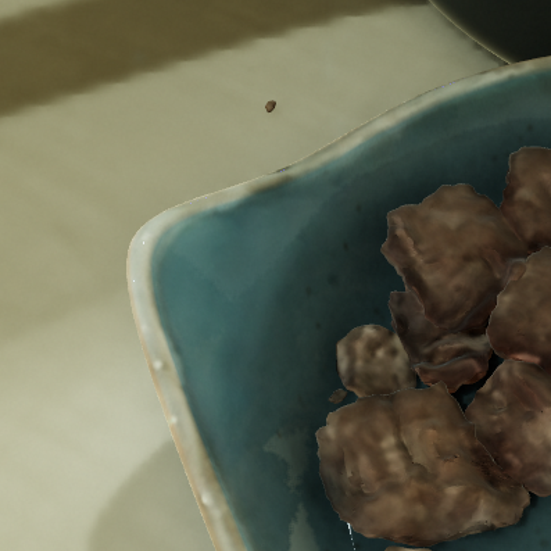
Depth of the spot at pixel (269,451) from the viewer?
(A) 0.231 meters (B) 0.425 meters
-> (A) 0.231 meters
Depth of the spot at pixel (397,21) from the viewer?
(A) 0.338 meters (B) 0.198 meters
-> (A) 0.338 meters
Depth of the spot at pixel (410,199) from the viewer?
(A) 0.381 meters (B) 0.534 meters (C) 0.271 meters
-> (C) 0.271 meters
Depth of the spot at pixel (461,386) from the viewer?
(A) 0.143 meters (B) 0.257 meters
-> (B) 0.257 meters
